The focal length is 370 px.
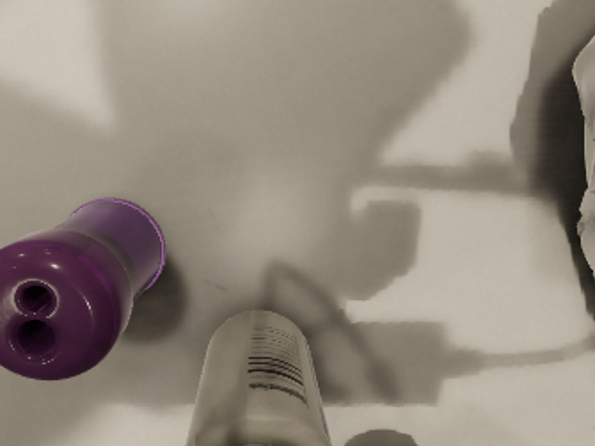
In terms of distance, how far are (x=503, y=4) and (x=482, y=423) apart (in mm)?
192

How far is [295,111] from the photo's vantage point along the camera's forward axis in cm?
14.9

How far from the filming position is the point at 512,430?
0.682ft

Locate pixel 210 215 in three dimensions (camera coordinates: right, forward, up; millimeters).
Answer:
(-40, 158, 5)

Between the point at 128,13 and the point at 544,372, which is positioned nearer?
the point at 128,13

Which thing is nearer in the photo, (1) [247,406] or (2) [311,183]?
(1) [247,406]

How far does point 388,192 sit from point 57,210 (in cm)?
14.4

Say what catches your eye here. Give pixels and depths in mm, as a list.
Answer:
- white bottle (260, 358): 133 mm
- purple pencil sharpener (111, 224): 128 mm

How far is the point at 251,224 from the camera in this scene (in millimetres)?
161

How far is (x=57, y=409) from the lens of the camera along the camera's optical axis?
0.585 feet

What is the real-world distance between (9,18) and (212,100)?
0.282ft

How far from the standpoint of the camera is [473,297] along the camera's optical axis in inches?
7.22

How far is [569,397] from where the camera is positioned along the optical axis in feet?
0.67

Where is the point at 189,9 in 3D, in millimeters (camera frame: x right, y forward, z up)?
(-44, 132, 85)

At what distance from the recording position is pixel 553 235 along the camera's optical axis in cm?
17.8

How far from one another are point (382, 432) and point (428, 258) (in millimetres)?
93

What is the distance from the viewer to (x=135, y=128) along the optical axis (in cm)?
14.3

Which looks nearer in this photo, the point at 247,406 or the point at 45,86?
the point at 247,406
